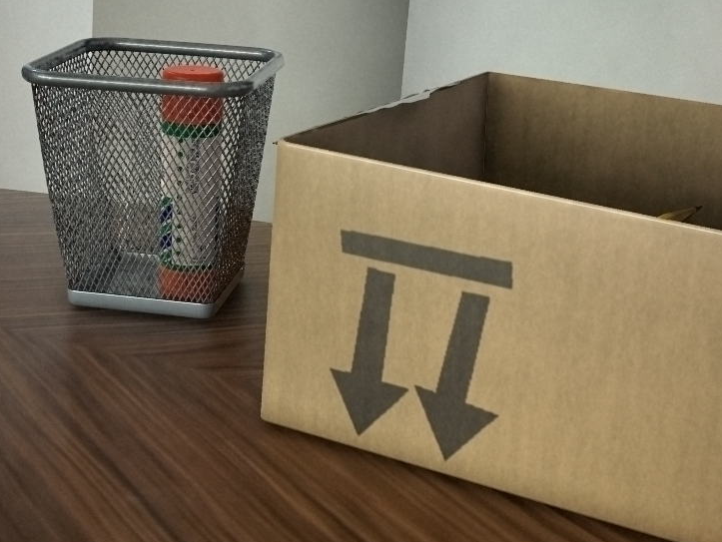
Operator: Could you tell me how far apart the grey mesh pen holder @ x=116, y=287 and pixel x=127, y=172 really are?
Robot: 169.9 centimeters
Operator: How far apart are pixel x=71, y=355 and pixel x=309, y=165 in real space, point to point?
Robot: 15.7 centimeters
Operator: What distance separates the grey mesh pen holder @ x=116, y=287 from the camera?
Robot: 64.2 centimeters
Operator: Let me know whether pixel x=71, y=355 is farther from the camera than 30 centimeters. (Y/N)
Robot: Y
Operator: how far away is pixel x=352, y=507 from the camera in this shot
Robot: 47.5 centimeters
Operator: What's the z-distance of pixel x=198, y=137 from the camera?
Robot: 60.4 centimeters
